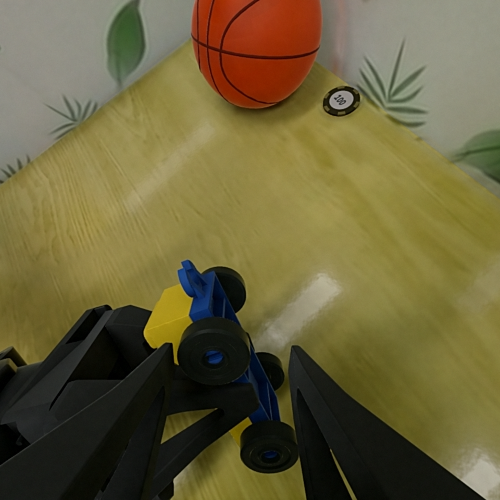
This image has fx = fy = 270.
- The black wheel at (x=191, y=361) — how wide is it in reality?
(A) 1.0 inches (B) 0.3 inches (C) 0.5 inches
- A
